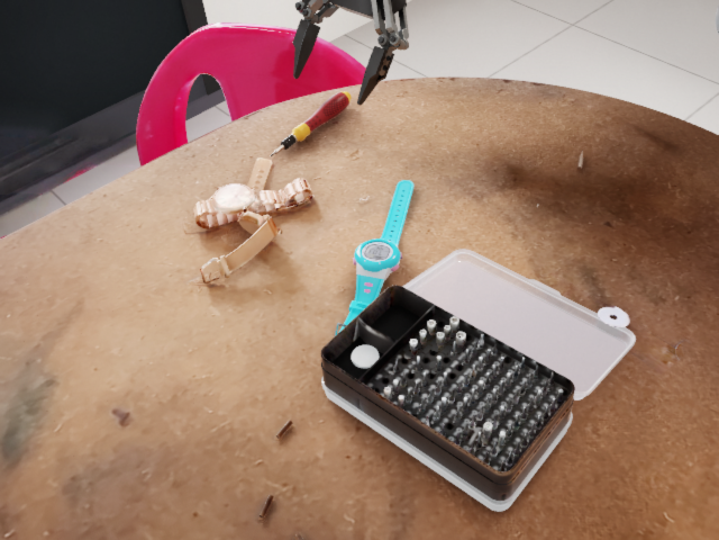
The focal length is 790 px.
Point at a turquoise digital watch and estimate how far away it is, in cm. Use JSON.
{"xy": [366, 258], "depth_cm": 66.8}
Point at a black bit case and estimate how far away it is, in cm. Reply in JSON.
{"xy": [455, 417], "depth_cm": 53.1}
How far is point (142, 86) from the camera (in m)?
2.46
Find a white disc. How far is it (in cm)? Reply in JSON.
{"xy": [607, 313], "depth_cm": 62.8}
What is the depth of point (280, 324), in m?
0.66
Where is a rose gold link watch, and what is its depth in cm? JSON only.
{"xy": [234, 201], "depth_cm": 73.3}
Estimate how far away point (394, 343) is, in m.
0.57
